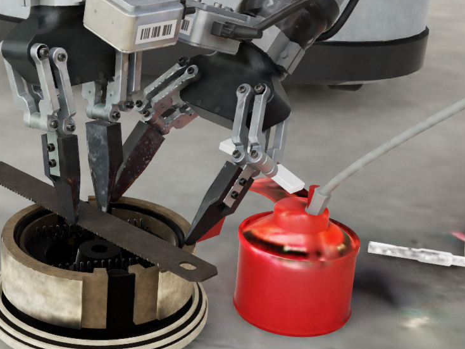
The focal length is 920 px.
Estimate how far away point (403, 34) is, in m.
1.07
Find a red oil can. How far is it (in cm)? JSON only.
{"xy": [304, 261], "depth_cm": 61.3}
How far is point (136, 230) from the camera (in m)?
0.58
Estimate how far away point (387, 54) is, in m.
1.06
